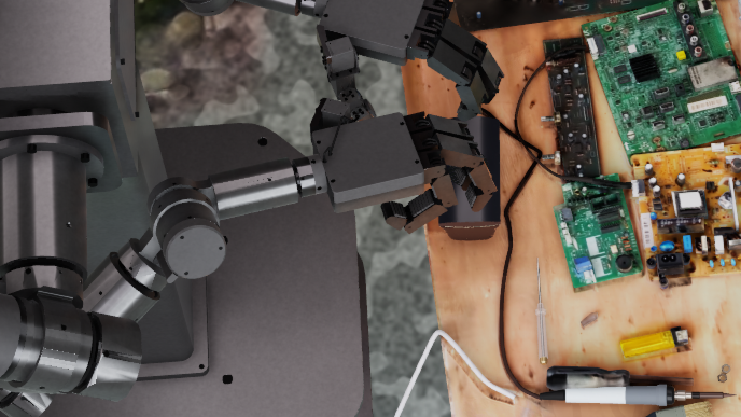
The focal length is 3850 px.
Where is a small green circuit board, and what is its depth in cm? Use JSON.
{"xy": [587, 228], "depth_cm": 441.2}
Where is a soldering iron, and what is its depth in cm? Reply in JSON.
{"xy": [641, 393], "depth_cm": 430.4}
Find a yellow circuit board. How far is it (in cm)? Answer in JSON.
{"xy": [683, 195], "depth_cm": 441.6}
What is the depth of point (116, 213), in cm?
434.3
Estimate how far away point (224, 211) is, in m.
4.127
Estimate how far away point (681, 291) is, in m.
4.384
